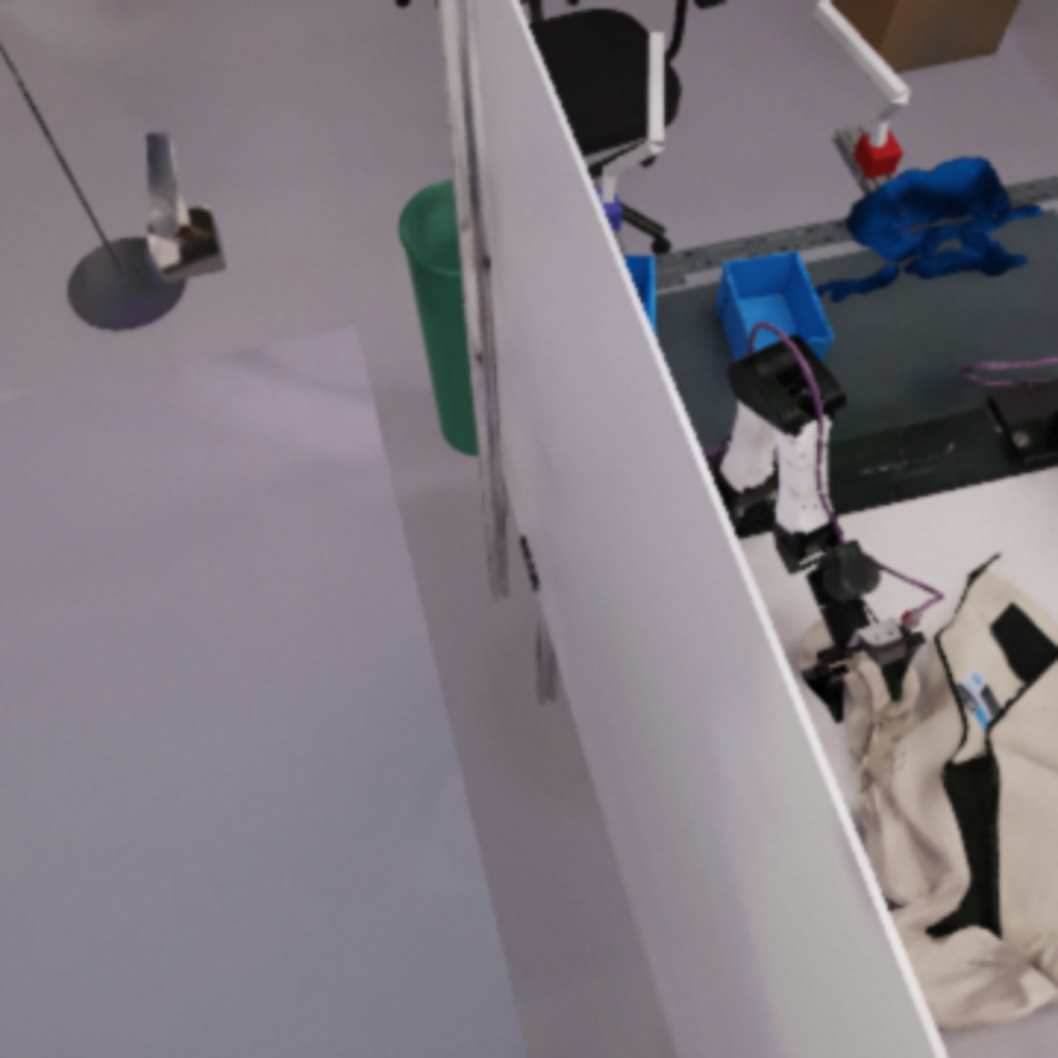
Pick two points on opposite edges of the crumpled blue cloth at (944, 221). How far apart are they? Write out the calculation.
True size ≈ 38.4 cm
Endpoints: (852, 237), (1039, 206)
Size in pixels = √((1039 - 852)² + (237 - 206)²) = 190 px
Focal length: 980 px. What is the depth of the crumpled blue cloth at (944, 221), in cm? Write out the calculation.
Depth = focal length × true size / size in pixels = 980 × 38.4 / 190 = 198.1 cm
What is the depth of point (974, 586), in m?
1.541
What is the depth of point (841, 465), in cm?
165.0
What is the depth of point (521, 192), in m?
0.942
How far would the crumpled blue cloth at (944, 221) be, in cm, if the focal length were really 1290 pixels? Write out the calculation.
Depth = focal length × true size / size in pixels = 1290 × 38.4 / 190 = 260.7 cm
